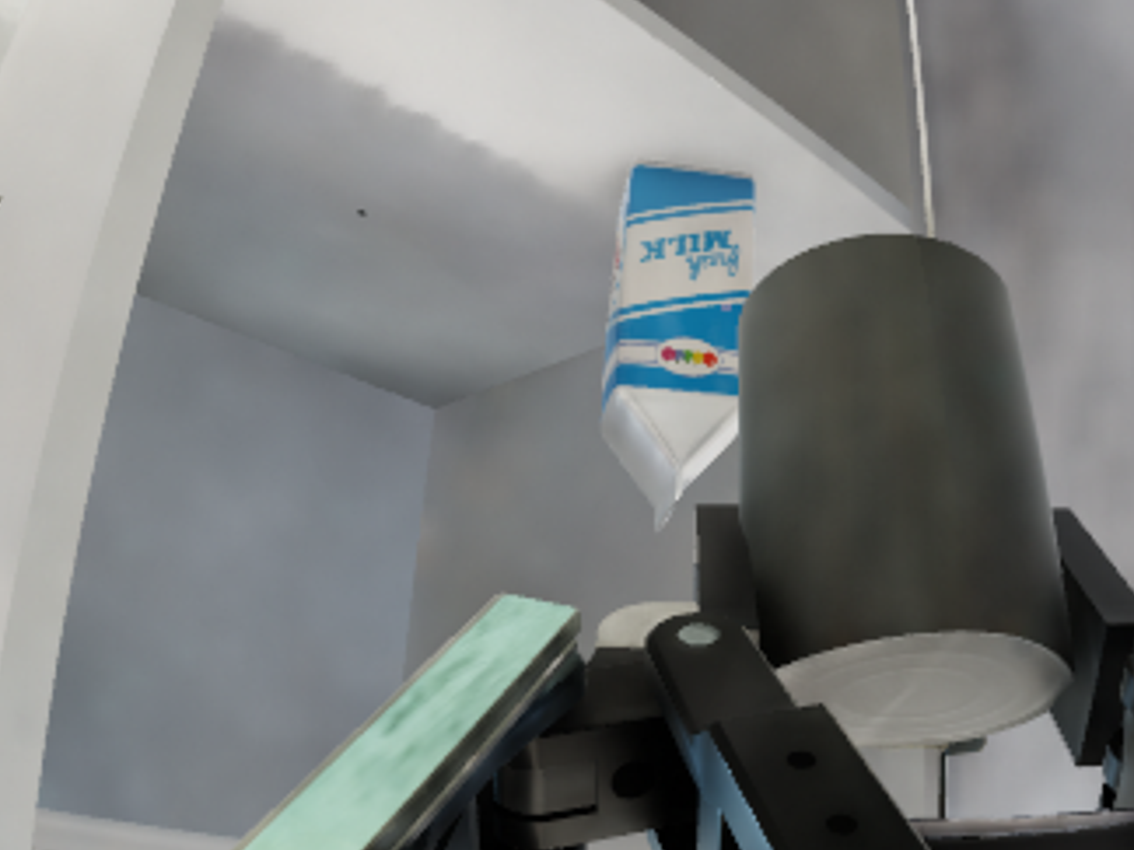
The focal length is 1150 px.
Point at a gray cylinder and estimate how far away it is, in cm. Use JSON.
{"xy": [925, 362], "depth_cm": 14.7}
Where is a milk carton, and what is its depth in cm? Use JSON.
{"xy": [666, 281], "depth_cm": 32.8}
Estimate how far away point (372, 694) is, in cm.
49.3
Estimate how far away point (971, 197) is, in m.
0.358
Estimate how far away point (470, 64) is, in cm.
30.4
